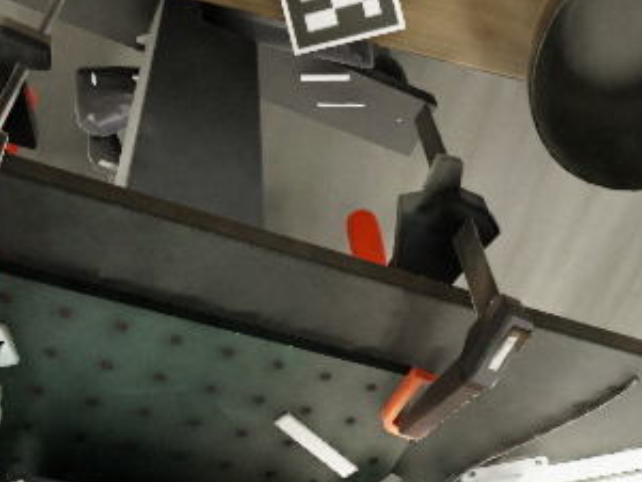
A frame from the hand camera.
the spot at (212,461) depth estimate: 18 inches
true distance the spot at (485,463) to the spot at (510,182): 34 inches
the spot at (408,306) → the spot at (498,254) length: 39 inches
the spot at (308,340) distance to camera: 17 inches
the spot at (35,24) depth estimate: 45 inches
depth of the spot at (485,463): 19 inches
